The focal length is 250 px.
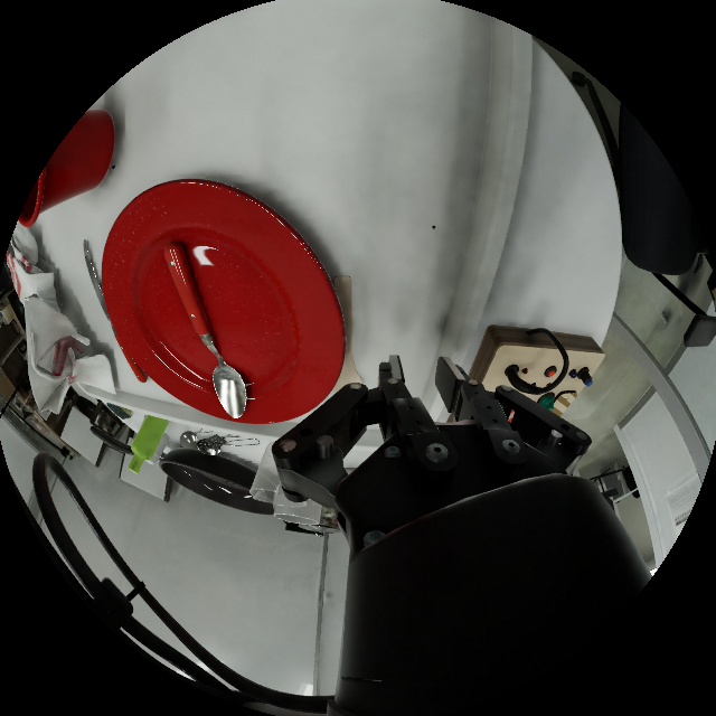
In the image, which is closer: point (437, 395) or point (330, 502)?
point (330, 502)

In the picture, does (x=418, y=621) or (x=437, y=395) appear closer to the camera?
(x=418, y=621)

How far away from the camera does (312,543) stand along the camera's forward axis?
40.84 inches

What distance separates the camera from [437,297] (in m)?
0.179

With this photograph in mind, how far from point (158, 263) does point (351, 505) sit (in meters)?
0.232

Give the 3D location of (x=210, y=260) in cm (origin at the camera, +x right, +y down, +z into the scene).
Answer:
(-11.3, -7.5, 16.1)

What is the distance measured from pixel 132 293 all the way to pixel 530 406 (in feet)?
1.046

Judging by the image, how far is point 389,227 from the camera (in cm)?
14.7

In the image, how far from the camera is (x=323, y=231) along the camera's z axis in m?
0.151

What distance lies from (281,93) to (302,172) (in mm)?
59

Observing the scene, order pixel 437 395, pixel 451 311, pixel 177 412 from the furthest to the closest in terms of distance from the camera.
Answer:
pixel 177 412
pixel 437 395
pixel 451 311

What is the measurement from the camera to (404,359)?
224 millimetres

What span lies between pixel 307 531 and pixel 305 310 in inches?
51.87

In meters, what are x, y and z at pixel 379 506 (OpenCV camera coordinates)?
(0.006, 0.040, 0.060)

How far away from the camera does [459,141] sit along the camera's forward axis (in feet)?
0.338

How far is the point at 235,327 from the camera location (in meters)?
0.203

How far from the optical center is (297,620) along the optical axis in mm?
708
